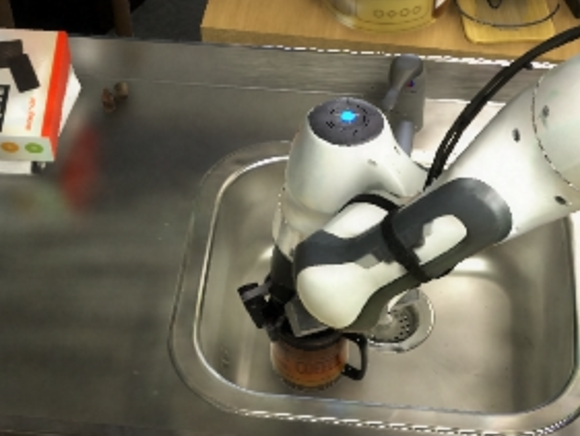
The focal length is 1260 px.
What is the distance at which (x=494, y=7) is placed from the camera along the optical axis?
1680 mm

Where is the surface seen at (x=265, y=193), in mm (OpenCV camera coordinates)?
(-31, -31, 1563)

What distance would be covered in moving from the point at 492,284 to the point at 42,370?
584 mm

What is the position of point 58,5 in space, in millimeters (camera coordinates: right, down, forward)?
(-551, -506, 3011)

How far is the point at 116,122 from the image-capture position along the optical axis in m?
1.580

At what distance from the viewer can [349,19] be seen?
1.672 meters

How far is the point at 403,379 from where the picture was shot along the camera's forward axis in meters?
1.498

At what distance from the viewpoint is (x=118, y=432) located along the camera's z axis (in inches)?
50.34

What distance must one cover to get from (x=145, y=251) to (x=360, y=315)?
1.344 feet

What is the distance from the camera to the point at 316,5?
5.622ft

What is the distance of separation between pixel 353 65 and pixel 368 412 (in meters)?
0.481

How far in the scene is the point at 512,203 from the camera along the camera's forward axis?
3.191 feet

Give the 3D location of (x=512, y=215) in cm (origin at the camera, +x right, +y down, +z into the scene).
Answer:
(17.2, -0.1, 97.7)

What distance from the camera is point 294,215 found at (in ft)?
4.017

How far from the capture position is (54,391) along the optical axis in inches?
51.69
